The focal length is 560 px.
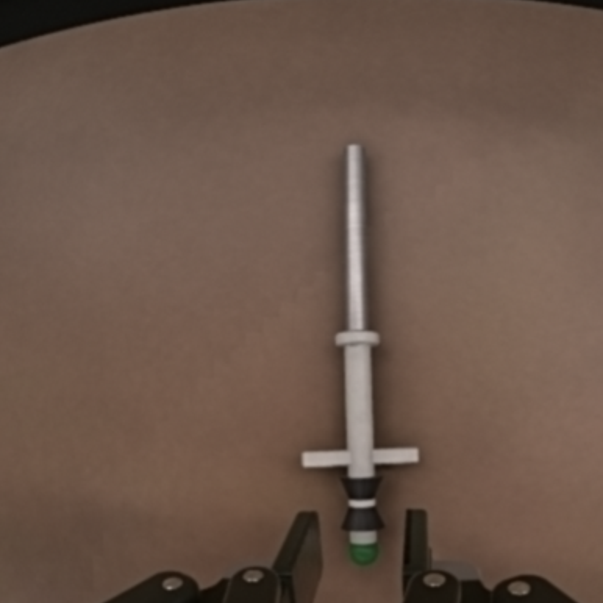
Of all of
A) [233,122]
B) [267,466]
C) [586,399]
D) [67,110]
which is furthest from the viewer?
[67,110]

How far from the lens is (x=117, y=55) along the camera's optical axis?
0.243m

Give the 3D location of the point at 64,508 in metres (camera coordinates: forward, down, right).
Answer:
(0.217, 0.084, -0.105)

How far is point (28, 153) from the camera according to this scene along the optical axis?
24.5cm

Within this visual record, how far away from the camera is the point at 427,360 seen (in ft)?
0.639

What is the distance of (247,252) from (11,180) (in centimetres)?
13.1

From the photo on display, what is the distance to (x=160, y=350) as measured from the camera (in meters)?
0.216

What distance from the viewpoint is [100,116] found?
239mm

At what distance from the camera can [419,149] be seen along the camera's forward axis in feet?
0.678

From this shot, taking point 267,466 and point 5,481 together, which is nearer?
point 267,466

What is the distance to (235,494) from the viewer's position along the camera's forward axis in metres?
0.202

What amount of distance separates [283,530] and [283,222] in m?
0.115

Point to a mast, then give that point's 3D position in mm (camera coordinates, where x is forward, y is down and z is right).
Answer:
(360, 549), at (175, 83, 18)

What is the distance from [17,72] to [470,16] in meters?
0.222

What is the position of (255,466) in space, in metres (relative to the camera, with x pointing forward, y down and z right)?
(0.202, 0.060, -0.018)

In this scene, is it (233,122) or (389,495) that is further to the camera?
(233,122)

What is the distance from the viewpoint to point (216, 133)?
0.225 meters

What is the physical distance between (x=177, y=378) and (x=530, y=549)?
148 mm
